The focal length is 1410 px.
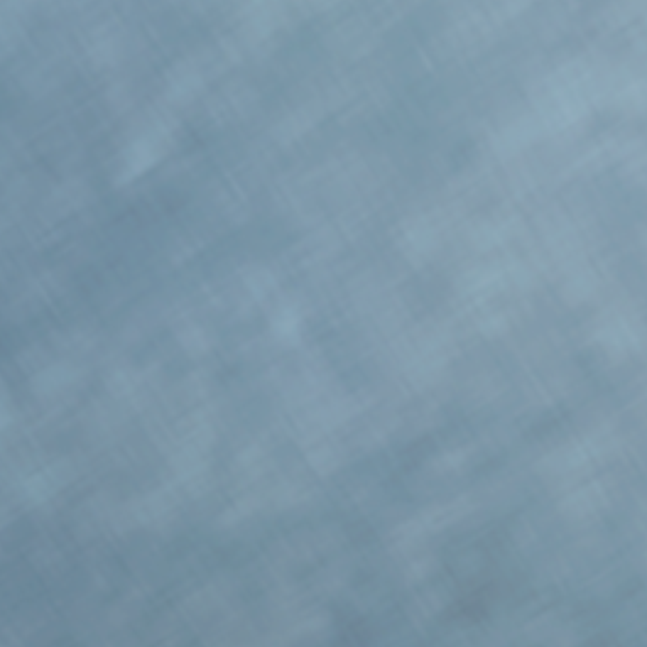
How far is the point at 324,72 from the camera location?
0.988 ft

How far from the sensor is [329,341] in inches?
12.18

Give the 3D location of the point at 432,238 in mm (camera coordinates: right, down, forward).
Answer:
(23, -18, 304)

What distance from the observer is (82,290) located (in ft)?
1.027

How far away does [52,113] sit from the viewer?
0.308m

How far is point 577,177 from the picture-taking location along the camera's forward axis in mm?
299

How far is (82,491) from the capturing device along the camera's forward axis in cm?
32.0

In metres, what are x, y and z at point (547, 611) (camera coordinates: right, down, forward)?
(0.051, 0.065, 0.314)

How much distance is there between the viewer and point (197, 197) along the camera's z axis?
30.8cm

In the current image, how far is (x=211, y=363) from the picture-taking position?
0.313 m

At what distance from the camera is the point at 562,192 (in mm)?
300
